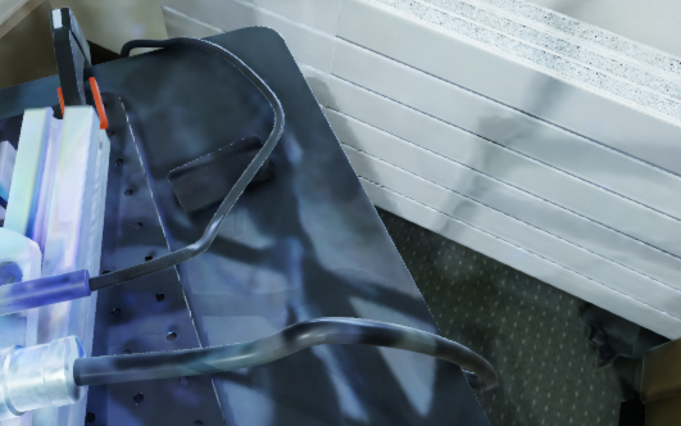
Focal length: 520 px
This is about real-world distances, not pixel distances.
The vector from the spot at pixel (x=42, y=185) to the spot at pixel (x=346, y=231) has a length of 19 centimetres.
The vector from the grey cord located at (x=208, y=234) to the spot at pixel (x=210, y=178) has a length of 8 centimetres.
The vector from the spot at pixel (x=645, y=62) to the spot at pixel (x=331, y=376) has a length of 59 centimetres.
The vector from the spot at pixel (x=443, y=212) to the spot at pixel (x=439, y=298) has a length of 27 centimetres.
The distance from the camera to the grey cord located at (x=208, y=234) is 28 centimetres.
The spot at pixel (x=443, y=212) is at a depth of 94 centimetres.
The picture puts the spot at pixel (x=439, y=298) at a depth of 113 centimetres.
